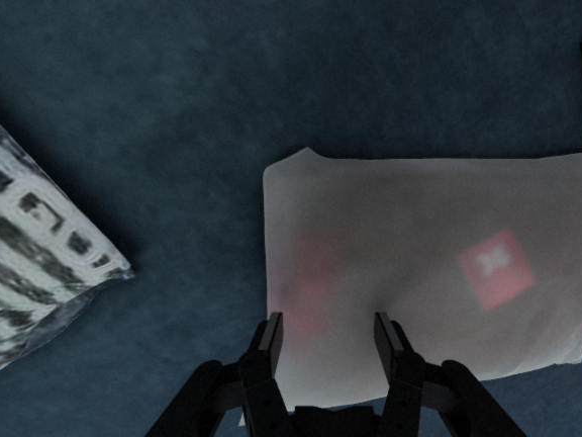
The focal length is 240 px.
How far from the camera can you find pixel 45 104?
184 millimetres

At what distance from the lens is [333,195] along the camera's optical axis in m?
0.163

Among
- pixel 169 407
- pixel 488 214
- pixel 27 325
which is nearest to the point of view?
pixel 169 407

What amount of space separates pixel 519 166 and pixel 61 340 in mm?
395

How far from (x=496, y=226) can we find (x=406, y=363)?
130 mm

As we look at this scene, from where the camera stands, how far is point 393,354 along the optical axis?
0.118m

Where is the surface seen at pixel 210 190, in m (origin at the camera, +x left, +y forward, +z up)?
(0.060, 0.197, 0.022)

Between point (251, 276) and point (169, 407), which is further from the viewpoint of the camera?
point (251, 276)

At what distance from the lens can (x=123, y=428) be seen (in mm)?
235

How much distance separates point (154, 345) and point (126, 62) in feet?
0.713

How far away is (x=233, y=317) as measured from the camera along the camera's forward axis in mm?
219

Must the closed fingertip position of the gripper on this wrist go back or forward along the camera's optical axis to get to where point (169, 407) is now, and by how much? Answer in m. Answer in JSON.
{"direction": "back", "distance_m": 0.059}

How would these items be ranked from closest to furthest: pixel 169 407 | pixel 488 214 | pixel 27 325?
pixel 169 407 < pixel 488 214 < pixel 27 325

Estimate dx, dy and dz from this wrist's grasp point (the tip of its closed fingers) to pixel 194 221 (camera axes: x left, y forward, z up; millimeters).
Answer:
(100, 42, 70)

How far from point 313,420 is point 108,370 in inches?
8.43

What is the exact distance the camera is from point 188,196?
198mm

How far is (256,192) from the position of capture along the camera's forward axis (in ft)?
0.652

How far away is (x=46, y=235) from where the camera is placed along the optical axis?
163 millimetres

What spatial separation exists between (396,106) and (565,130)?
17.5cm

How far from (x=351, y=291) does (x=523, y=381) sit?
0.286 meters

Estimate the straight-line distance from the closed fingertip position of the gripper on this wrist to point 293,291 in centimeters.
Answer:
3.5

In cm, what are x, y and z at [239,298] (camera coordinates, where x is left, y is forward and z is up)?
(4.1, 21.6, -7.0)

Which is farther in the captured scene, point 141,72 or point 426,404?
point 141,72

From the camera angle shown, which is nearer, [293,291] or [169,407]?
[169,407]

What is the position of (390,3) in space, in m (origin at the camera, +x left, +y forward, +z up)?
(-0.078, 0.174, 0.164)

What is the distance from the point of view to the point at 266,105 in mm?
186

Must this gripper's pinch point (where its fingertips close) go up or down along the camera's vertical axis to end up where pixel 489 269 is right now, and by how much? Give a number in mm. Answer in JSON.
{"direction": "up", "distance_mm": 33}
